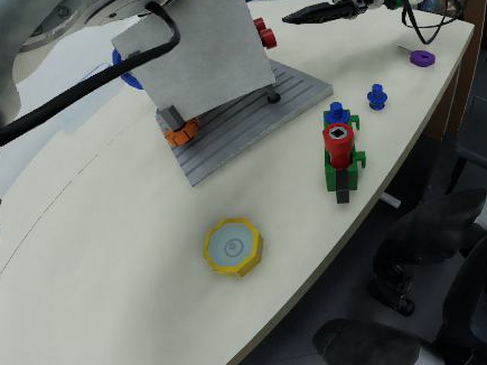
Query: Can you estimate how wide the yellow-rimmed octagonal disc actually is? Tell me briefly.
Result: 4.5cm, roughly.
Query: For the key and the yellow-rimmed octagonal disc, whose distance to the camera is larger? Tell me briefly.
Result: The key.
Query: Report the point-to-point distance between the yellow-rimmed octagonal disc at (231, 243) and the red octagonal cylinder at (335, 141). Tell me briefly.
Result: Roughly 10.9cm.
